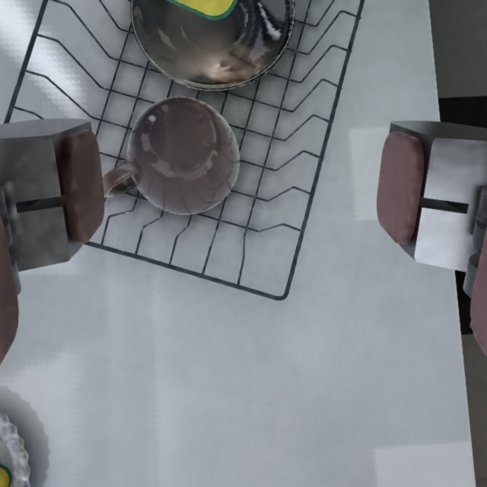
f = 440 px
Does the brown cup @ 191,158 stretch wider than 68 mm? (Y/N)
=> Y
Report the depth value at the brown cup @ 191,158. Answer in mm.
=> ~351 mm
